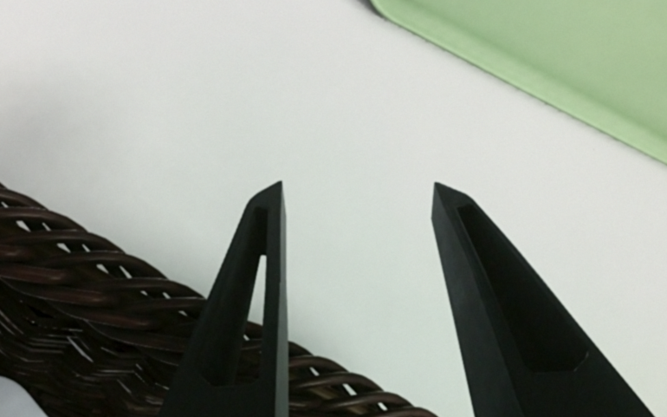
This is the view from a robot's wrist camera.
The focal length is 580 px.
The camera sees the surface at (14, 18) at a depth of 23.4 cm.
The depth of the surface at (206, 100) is 26.5 cm.
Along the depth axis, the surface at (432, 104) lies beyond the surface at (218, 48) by 5.5 cm.
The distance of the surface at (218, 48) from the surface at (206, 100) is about 2.8 cm.
